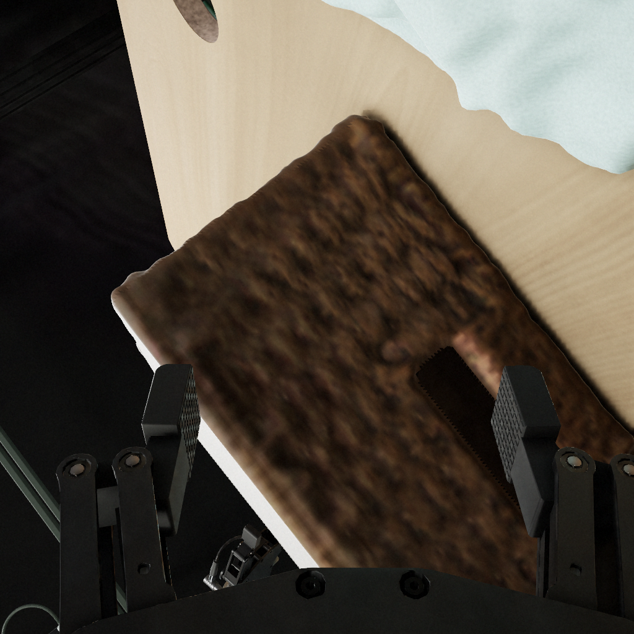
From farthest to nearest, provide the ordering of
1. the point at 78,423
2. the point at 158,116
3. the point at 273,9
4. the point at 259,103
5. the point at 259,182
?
the point at 78,423, the point at 158,116, the point at 259,182, the point at 259,103, the point at 273,9

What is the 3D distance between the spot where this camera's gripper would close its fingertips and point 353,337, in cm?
9.5

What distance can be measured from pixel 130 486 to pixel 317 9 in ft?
0.660

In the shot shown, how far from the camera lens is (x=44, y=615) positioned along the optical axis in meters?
1.502

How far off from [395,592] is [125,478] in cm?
5.4

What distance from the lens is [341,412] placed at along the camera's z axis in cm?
23.8

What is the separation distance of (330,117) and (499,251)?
101 millimetres

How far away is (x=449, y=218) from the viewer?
0.260 metres

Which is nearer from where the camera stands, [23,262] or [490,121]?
[490,121]

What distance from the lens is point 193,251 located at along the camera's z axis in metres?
0.240

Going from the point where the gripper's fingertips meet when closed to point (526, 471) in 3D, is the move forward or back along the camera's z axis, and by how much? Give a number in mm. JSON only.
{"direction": "back", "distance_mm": 20}

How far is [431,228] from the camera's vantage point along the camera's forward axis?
0.847 ft

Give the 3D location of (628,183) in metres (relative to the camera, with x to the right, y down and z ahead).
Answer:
(0.086, -0.037, 0.184)

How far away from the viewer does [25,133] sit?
1832 mm

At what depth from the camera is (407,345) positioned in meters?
0.248

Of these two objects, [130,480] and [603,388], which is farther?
[603,388]

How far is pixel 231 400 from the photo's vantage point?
230 mm

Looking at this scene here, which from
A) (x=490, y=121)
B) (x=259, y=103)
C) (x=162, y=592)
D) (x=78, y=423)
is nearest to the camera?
(x=162, y=592)

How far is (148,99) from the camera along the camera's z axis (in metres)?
0.522

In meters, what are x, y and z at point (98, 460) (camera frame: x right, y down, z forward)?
(-0.524, 0.346, 1.599)

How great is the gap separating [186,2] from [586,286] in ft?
0.881

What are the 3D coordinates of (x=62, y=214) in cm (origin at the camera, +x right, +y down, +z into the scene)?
(-66.9, -27.0, 175.3)

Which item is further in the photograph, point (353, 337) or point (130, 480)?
point (353, 337)

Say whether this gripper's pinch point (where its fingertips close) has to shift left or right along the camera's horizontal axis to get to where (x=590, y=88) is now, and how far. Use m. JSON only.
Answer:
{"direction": "right", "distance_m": 0.058}

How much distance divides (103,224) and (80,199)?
109mm

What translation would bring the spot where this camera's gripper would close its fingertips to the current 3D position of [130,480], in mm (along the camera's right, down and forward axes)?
(-41, 11, -28)

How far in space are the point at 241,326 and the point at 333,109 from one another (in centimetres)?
11.4
